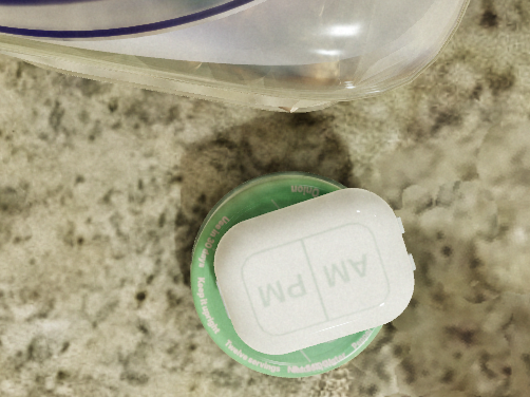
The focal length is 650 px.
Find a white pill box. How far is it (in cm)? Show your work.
Position in the image: (304, 289)
Edges: (222, 301), (404, 243)
Span in the image = sqrt((404 - 222)^2 + (301 - 243)^2) = 191 px
Actual span: about 5.9 cm
Depth = focal length * actual span / span in the image = 650 * 5.9 / 191 = 20.1 cm
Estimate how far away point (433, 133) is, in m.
0.228
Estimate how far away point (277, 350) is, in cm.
20.5
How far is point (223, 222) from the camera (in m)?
0.218
